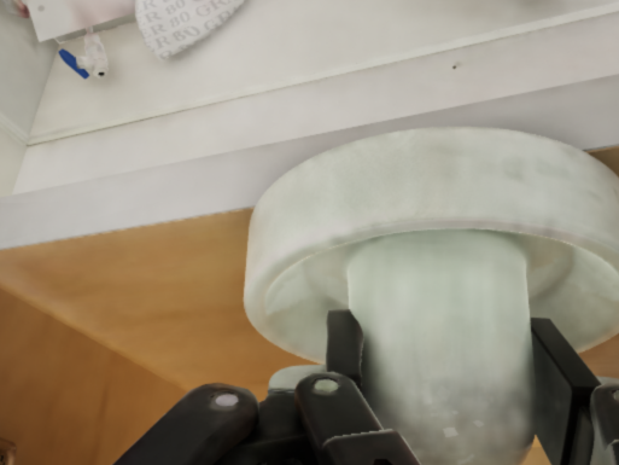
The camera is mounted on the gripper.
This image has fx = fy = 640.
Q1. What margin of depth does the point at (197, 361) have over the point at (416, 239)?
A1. 12.0 cm

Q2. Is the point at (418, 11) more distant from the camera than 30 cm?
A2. yes

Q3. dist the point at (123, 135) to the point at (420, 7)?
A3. 32.6 cm

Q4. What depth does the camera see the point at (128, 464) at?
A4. 9.7 cm

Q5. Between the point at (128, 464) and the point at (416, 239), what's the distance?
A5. 8.2 cm

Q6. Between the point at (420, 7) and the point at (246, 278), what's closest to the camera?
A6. the point at (246, 278)

